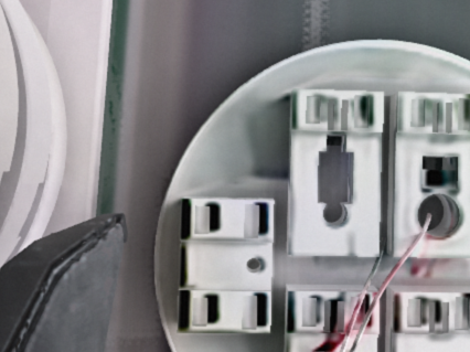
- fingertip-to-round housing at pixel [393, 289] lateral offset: right by 0.01 m
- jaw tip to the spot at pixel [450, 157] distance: 0.05 m
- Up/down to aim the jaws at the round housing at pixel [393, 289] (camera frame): down
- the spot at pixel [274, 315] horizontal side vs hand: left
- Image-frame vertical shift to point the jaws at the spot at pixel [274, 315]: down
